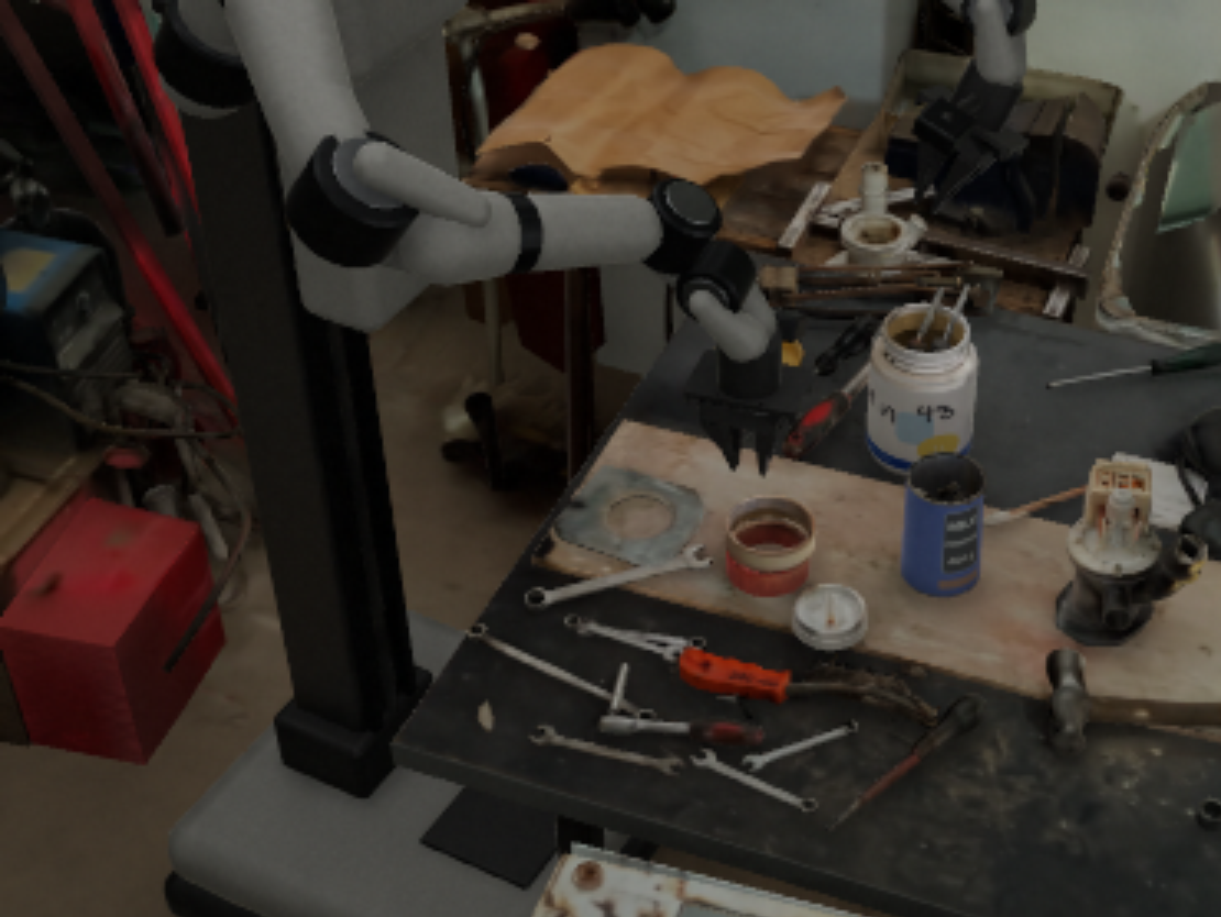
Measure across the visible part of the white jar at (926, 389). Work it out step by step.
Physical span ~ 10.3 cm
Edge pixels: (868, 389), (975, 389)
Span in pixels = 975 - 868 = 107 px
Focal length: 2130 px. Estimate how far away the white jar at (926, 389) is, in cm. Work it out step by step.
Depth = focal length * physical span / span in pixels = 2130 * 10.3 / 107 = 205.0 cm
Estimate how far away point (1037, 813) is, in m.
1.779
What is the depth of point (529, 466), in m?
3.315
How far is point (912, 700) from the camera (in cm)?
184.9
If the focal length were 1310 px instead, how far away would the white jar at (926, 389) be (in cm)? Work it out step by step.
Depth = focal length * physical span / span in pixels = 1310 * 10.3 / 107 = 126.1 cm
